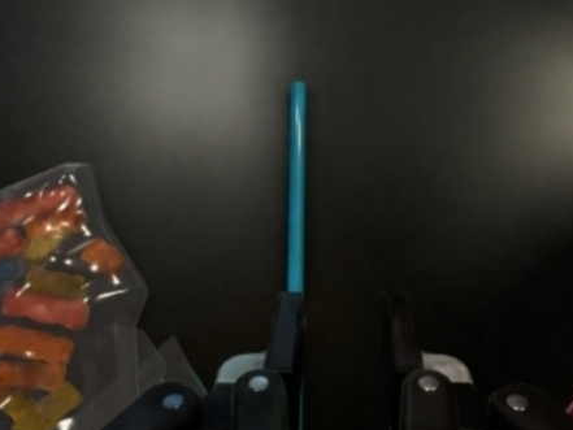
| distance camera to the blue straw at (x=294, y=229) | 27.8 cm. |
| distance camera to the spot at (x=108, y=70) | 30.3 cm. |
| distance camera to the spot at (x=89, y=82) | 30.3 cm. |
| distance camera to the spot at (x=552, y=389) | 26.6 cm. |
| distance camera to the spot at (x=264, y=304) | 28.0 cm. |
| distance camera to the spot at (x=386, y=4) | 30.1 cm. |
